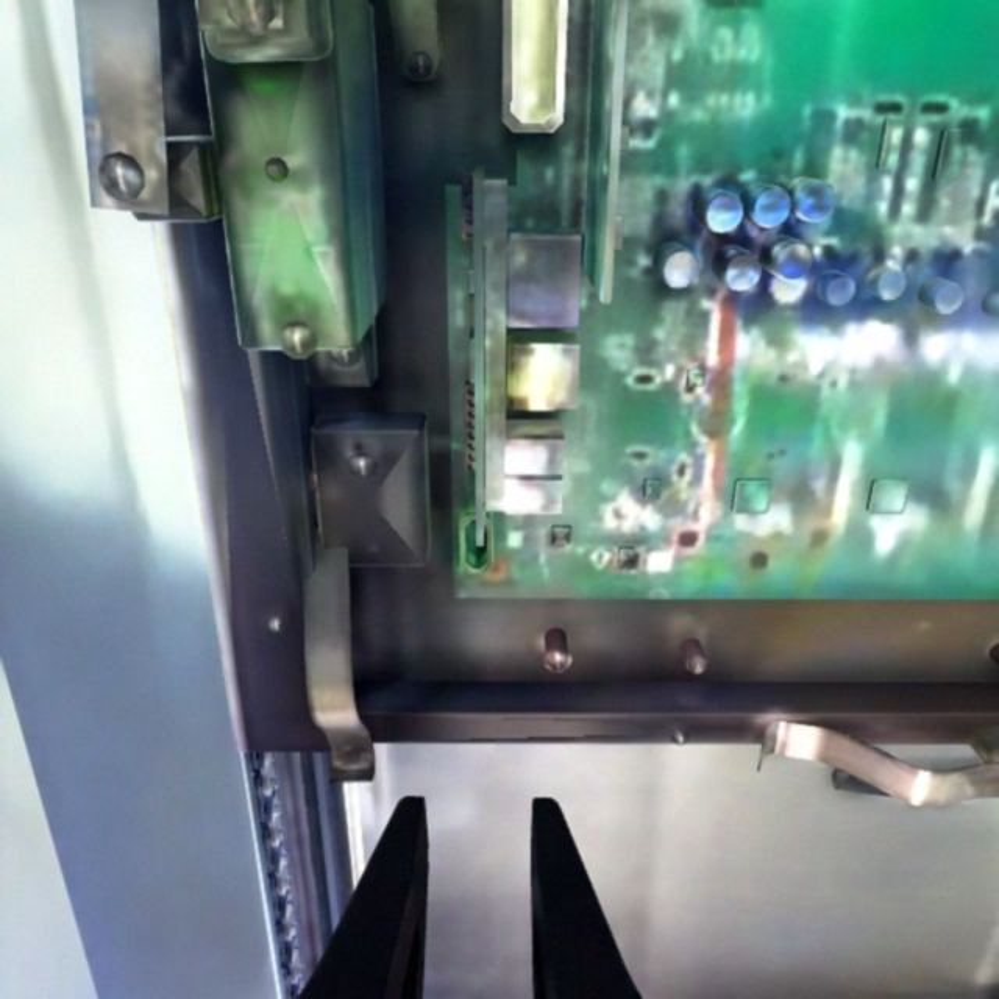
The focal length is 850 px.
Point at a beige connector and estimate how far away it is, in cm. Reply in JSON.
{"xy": [531, 61], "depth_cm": 15.9}
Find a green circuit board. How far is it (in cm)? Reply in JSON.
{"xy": [597, 219], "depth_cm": 15.3}
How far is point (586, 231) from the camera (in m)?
0.172
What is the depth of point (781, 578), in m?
0.209
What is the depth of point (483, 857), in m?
0.387
